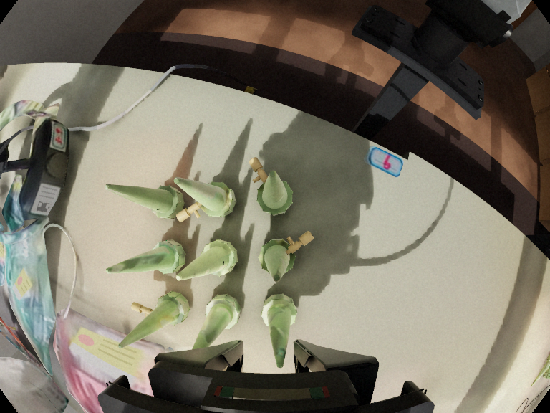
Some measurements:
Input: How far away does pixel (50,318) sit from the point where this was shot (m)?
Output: 0.171 m
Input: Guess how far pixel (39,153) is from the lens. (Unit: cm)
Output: 16.9 cm
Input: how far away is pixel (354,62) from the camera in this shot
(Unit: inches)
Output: 40.2 in
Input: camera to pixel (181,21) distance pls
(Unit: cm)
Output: 107.5 cm
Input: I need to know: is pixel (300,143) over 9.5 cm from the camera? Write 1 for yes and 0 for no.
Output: 1
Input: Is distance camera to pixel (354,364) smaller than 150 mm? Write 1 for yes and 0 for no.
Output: 1
